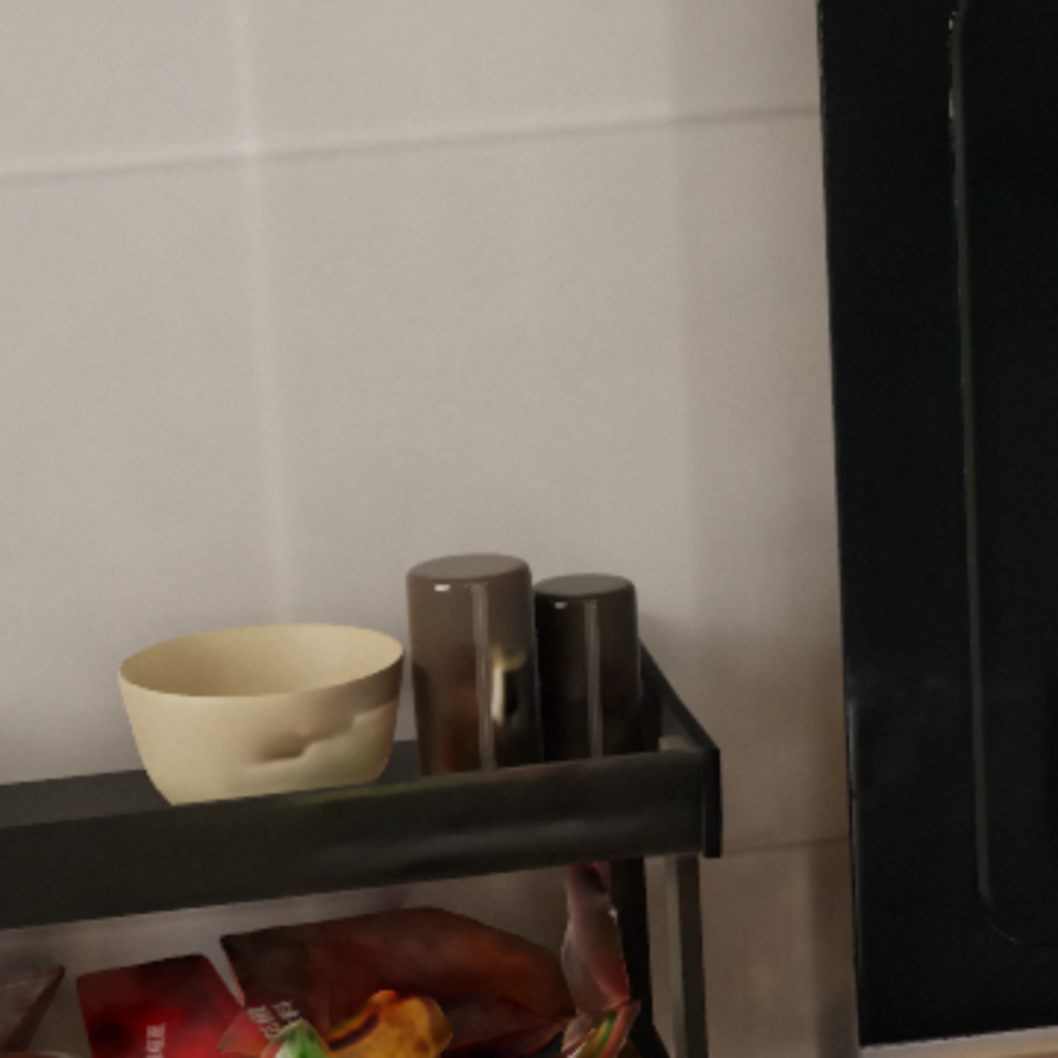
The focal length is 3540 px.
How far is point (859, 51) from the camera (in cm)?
128.7
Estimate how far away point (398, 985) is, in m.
1.34
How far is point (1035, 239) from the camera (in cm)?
130.8
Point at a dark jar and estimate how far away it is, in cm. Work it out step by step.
Position in the image: (501, 718)
Edge pixels: (411, 667), (537, 658)
Span in the image = sqrt((537 - 411)^2 + (667 - 658)^2) = 126 px
Actual span ≈ 4.6 cm
Distance from the camera = focal length * actual span / span in the image = 3540 * 4.6 / 126 = 129.2 cm
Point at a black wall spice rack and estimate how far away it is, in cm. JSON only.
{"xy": [618, 800], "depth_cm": 127.4}
